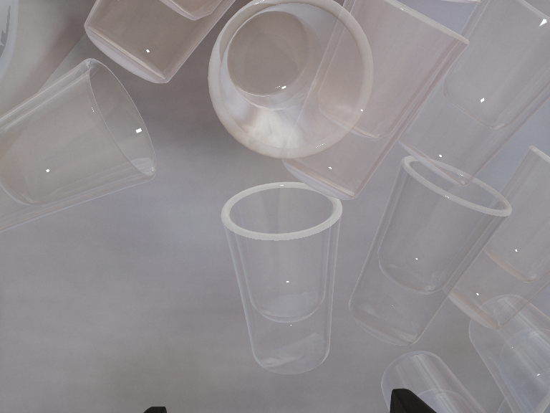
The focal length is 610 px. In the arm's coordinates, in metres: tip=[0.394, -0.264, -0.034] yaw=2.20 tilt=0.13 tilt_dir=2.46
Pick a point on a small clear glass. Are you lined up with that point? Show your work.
Small clear glass: at (263, 231)
Spot straight below the gripper: (247, 272)
Error right in the image ~ 0.008 m
Error up in the image ~ 0.002 m
Image right, in the arm's axes = (cos(yaw), sin(yaw)) = (cos(2.20), sin(2.20)) = (-0.589, 0.808)
Image up, in the arm's axes = (-sin(yaw), cos(yaw)) = (-0.808, -0.589)
Move = error right * image right + error up * image up = 0.008 * (-0.589, 0.808) + 0.002 * (-0.808, -0.589) = (-0.006, 0.005) m
Goal = tip + move = (0.394, -0.264) + (-0.006, 0.005) = (0.388, -0.259) m
Distance to move = sqrt((-0.006)**2 + 0.005**2) = 0.008 m
Lined up (within 0.02 m)? 0.008 < 0.02, so yes
